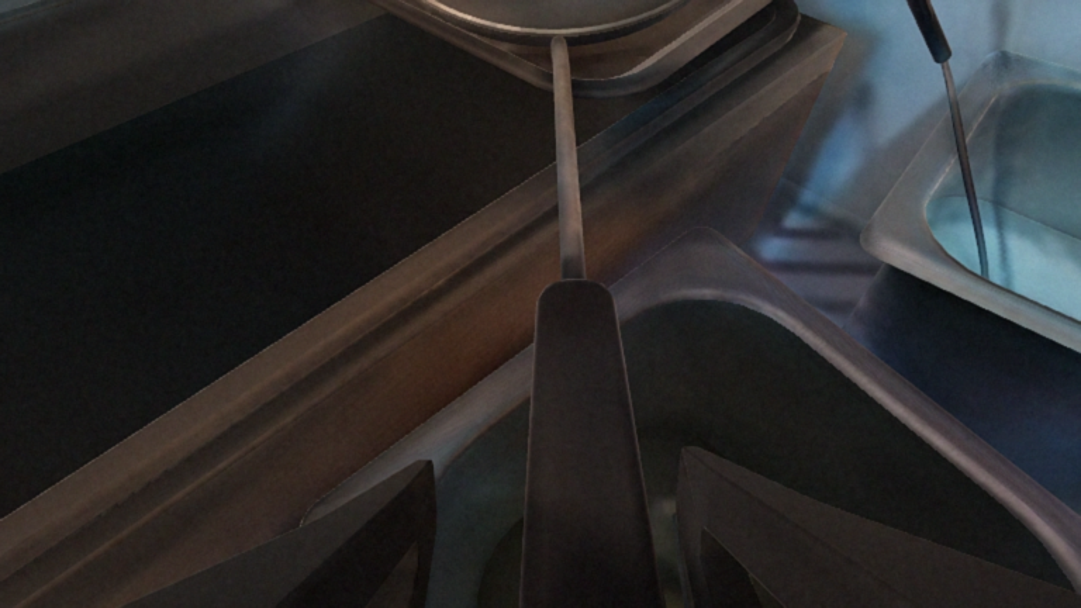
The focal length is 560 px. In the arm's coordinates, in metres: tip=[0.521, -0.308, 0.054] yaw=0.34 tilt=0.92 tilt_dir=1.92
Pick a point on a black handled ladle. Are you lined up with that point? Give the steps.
Black handled ladle: at (926, 23)
Going straight down, the gripper lands at: (555, 493)
Error right in the image ≈ 0.134 m
Error up in the image ≈ 0.165 m
Image right, in the arm's axes = (cos(yaw), sin(yaw)) = (cos(0.34), sin(0.34)) = (0.943, 0.333)
Image up, in the arm's axes = (-sin(yaw), cos(yaw)) = (-0.333, 0.943)
Move = error right · image right + error up · image up = 0.134 · (0.943, 0.333) + 0.165 · (-0.333, 0.943) = (0.071, 0.200) m
New position = tip + move = (0.521, -0.308) + (0.071, 0.200) = (0.592, -0.108) m
Distance to move = √(0.071² + 0.200²) = 0.212 m
Lined up (within 0.02 m)? 0.212 ≥ 0.02, so no
